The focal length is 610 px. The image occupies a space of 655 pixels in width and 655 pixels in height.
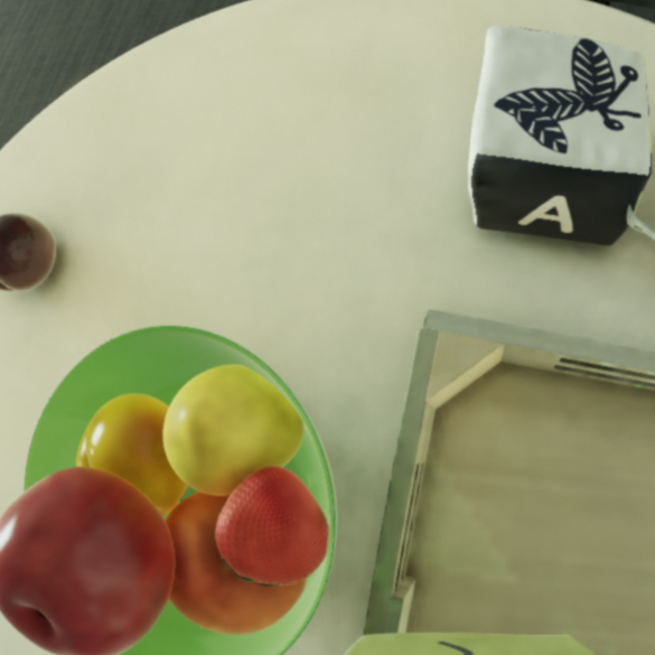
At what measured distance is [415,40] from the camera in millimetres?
354

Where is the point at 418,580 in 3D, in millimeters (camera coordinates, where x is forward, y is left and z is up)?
(282, -42, -125)

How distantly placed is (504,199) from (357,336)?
10.5 cm

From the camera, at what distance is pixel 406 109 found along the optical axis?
1.129 ft

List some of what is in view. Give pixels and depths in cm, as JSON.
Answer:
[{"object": "red fruit", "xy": [275, 523], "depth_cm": 21.1}, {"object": "yellow lemon", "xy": [258, 419], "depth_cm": 23.5}, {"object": "dark purple plum", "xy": [16, 236], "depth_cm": 34.5}, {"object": "large red apple", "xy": [65, 536], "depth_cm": 19.9}]

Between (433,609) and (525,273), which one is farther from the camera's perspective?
(525,273)

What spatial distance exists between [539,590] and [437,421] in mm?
100

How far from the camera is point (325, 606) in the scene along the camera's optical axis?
29.6 cm

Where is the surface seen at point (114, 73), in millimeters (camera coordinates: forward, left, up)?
(411, 164, 186)

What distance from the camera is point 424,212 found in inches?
12.87

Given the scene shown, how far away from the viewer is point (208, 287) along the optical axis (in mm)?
350

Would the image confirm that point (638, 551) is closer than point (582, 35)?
Yes

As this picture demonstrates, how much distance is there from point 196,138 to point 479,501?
0.910 ft

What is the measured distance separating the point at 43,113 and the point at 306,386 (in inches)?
12.07

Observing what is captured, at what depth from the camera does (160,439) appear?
0.850 feet

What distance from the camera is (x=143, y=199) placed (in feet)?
1.234

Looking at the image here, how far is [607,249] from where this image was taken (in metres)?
0.298

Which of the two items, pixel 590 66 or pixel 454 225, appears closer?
pixel 590 66
